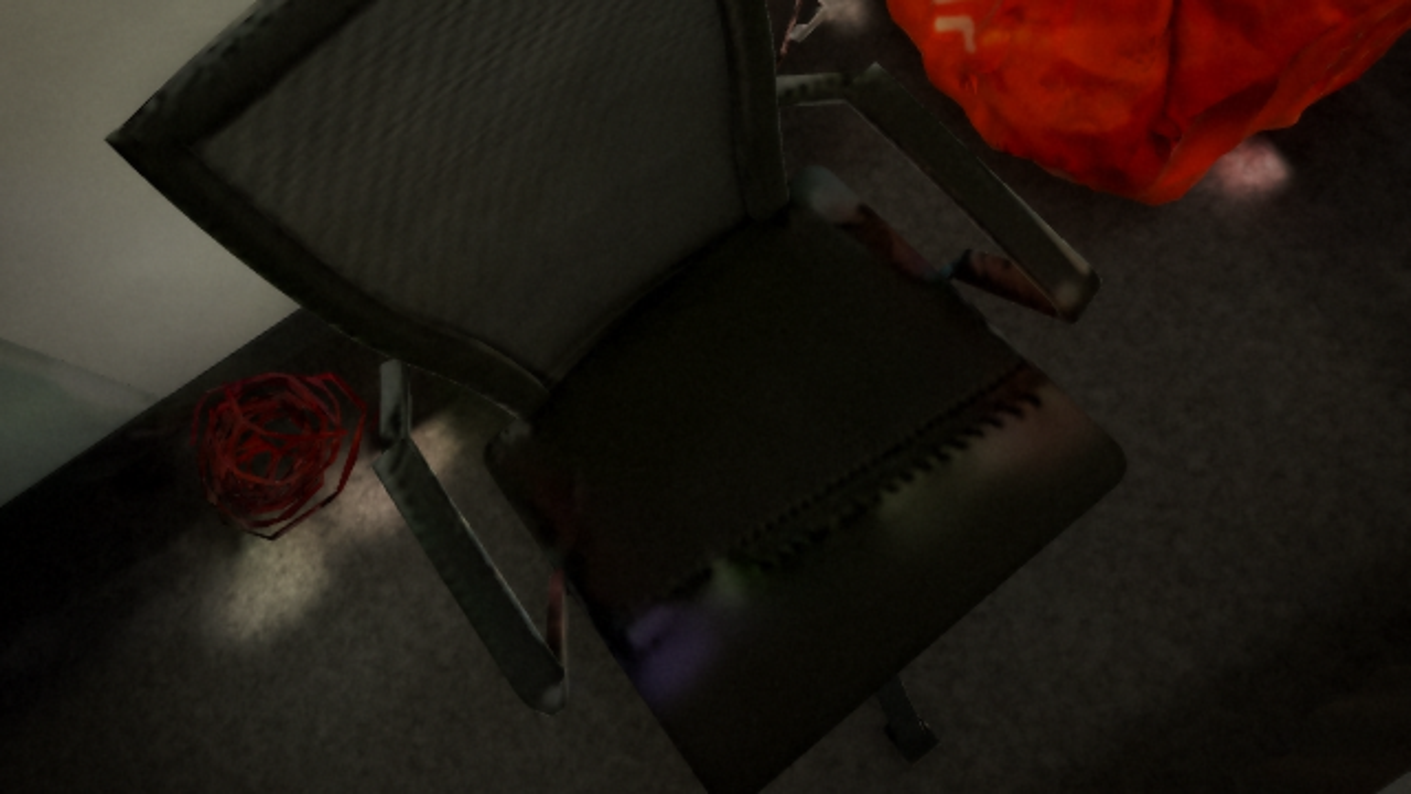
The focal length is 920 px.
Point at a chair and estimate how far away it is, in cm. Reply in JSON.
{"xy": [792, 565], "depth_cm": 87.4}
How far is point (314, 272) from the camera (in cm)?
68.2
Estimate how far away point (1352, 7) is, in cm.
105.0
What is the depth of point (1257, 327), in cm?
128.8
